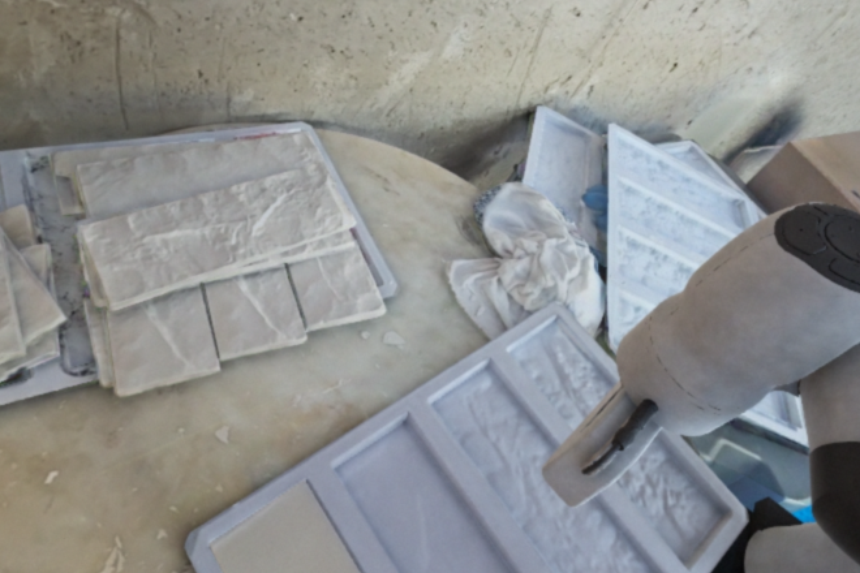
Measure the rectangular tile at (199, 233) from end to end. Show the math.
Physical span: about 29.7 cm
Edge pixels: (92, 269), (335, 188)
Apparent span = sqrt((335 - 92)^2 + (269 - 188)^2) = 256 px
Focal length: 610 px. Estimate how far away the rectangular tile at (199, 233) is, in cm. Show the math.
Depth = focal length * physical span / apparent span = 610 * 29.7 / 256 = 70.8 cm
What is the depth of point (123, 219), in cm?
67.1
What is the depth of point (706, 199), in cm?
119.8
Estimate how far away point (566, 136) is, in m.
1.21
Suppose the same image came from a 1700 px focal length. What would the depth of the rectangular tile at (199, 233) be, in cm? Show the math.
Depth = focal length * physical span / apparent span = 1700 * 29.7 / 256 = 197.2 cm
